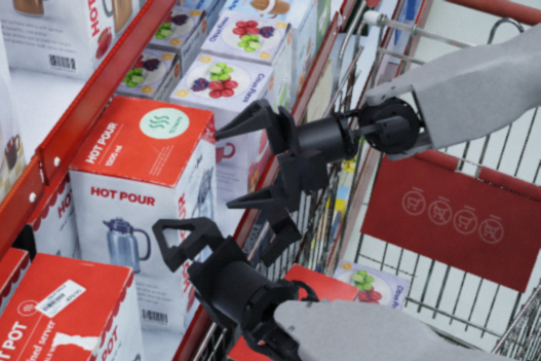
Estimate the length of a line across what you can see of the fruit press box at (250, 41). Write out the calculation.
True span ≈ 13.9 cm
Edges: (219, 16), (291, 74)
Apparent span = sqrt((291 - 219)^2 + (74 - 16)^2) = 92 px
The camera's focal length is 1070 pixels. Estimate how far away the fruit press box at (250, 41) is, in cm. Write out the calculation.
Distance = focal length * true span / apparent span = 1070 * 13.9 / 92 = 161.7 cm
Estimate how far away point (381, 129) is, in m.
1.295
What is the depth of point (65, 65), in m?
1.177
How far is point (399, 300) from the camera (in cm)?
154.5
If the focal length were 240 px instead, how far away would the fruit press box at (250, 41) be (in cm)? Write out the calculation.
Distance = focal length * true span / apparent span = 240 * 13.9 / 92 = 36.3 cm
